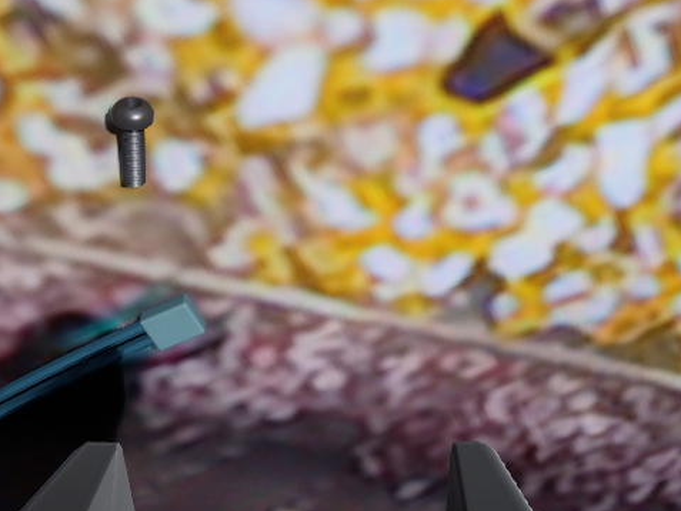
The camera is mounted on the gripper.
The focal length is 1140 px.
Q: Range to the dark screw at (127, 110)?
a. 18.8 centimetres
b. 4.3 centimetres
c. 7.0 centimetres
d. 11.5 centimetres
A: a
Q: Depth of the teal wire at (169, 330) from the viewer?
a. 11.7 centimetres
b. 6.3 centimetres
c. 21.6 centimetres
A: c
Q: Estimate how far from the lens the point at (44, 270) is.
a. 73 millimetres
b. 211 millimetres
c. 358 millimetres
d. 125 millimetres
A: b
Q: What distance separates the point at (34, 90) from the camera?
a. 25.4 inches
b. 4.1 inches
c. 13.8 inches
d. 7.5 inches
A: d
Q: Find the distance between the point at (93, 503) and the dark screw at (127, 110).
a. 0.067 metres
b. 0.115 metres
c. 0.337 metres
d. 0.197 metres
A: b
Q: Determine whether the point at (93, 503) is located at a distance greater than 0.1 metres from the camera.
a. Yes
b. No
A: b
